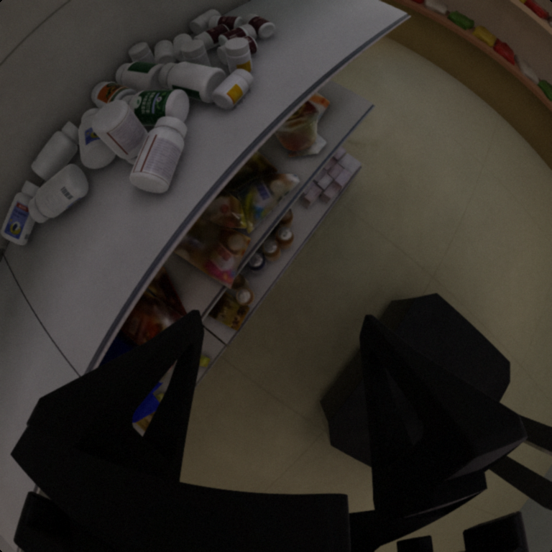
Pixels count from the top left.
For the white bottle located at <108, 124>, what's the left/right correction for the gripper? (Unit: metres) The sideways correction needed to align the end effector with the white bottle located at <108, 124> is 0.182 metres left.
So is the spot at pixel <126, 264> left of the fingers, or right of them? With respect to the fingers, the spot at pixel <126, 264> is located on the left.
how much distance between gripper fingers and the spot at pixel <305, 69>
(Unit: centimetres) The distance from the fingertips to the spot at pixel <305, 69> is 37.5 centimetres.
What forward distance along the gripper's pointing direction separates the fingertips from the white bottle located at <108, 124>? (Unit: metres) The forward distance from the fingertips along the gripper's axis to the white bottle located at <108, 124> is 0.170 metres.
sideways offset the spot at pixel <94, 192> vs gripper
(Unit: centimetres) The left/right displacement of the spot at pixel <94, 192> relative to the tool tip is 25.3 centimetres left.
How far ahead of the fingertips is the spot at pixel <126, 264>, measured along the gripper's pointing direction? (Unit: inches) The remaining forward travel before the fingers are even with the spot at pixel <126, 264> is 5.7 inches.
